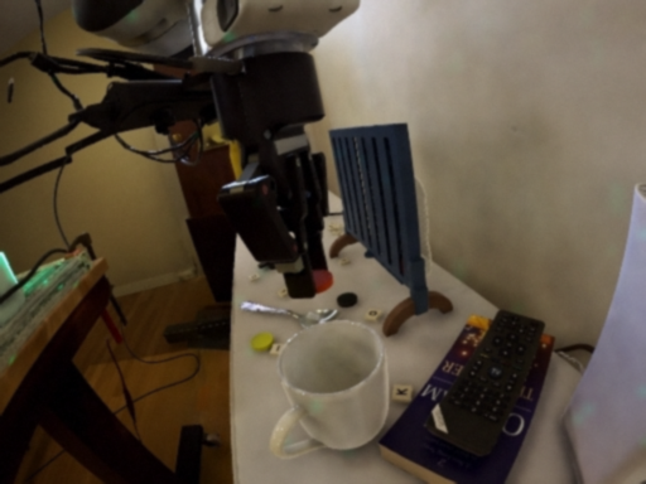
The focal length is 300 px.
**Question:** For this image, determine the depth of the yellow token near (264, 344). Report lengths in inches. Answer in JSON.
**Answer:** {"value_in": 14.8}

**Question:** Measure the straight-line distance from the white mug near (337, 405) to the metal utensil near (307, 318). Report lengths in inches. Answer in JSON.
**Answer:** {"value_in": 9.6}

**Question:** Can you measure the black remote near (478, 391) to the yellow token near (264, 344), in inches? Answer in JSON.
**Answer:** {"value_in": 10.7}

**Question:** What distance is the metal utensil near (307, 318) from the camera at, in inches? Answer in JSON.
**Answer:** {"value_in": 16.5}

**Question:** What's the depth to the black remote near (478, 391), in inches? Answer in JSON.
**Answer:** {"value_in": 7.6}

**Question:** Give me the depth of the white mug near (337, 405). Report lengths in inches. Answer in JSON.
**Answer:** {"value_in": 7.0}

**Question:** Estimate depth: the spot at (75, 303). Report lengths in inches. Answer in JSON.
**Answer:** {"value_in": 16.0}

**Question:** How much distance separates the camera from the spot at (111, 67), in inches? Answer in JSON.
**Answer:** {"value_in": 6.5}

